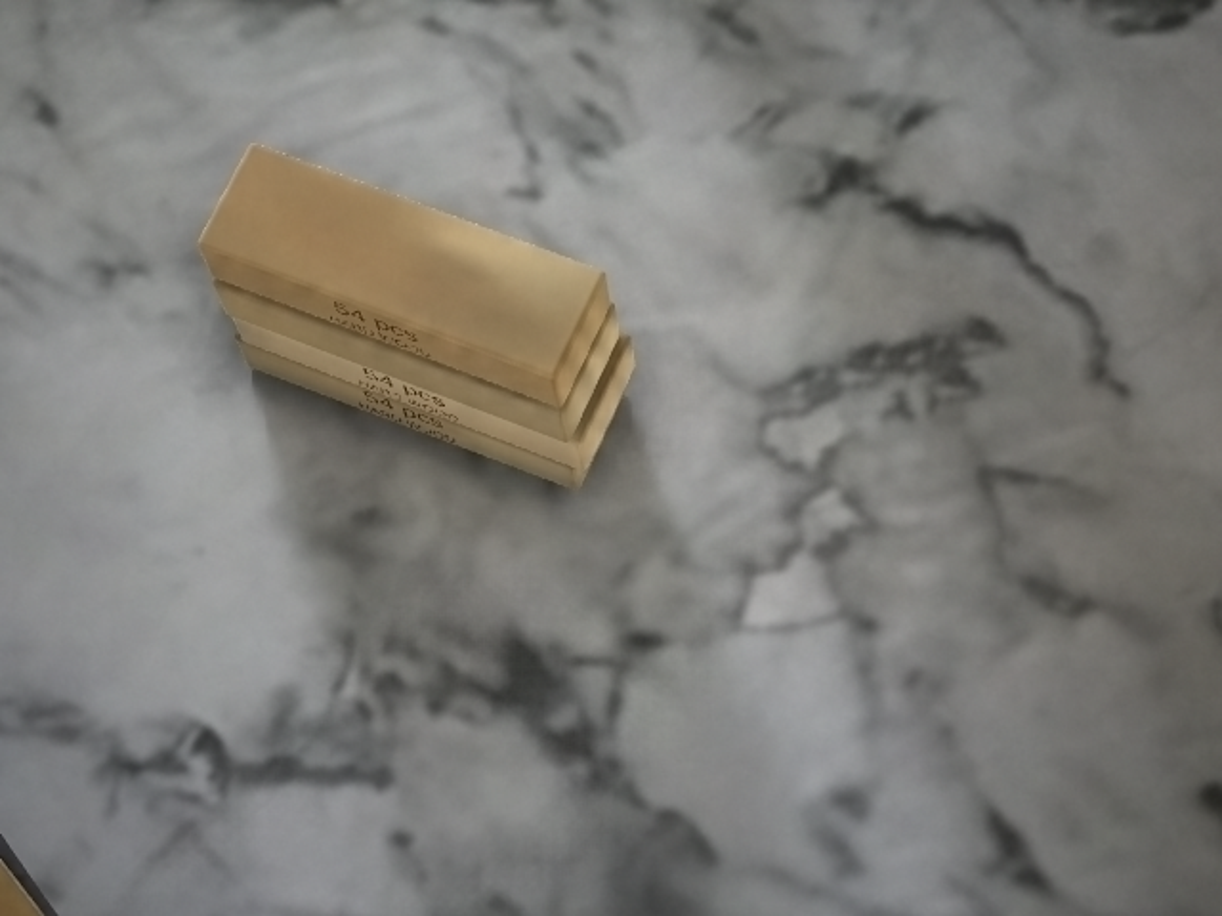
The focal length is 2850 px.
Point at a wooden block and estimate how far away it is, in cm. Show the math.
Pixel: (304, 256)
Opposite edges: (219, 202), (591, 343)
Apparent size = sqrt((591 - 219)**2 + (343 - 202)**2) = 398 px
Real size ~ 7.5 cm
Distance = focal length * real size / apparent size = 2850 * 7.5 / 398 = 53.7 cm
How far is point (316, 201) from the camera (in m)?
0.529
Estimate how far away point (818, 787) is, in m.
0.543
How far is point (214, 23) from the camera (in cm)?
61.4
